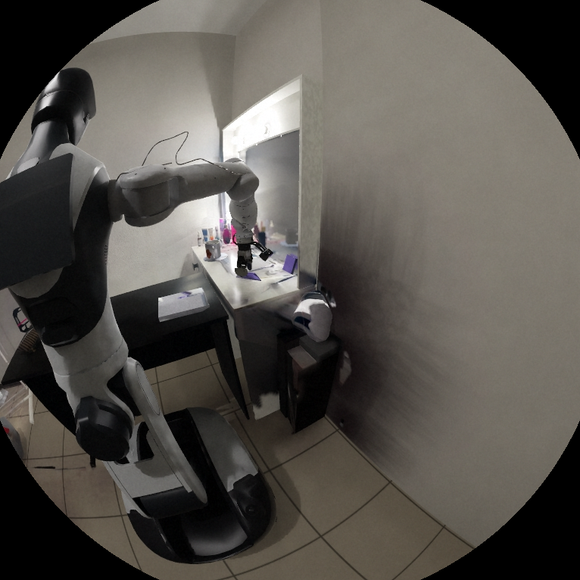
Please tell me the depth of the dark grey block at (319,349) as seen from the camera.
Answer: 835 mm
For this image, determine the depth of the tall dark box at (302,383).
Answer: 848 mm
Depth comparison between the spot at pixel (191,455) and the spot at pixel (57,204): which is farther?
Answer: the spot at pixel (191,455)
